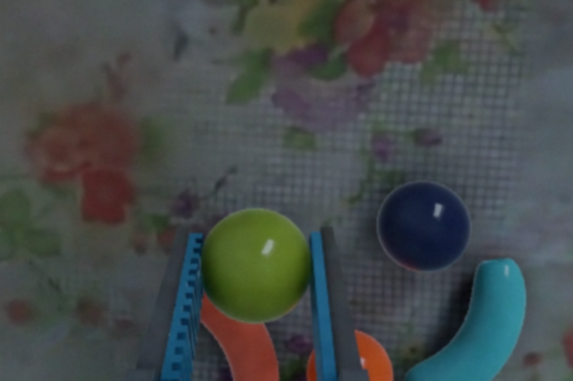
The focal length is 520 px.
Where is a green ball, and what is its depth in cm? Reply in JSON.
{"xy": [255, 271], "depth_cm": 13.7}
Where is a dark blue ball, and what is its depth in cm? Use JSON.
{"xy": [416, 210], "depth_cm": 17.6}
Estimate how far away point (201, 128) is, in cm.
20.8
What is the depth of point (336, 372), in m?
0.113
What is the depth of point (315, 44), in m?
0.199
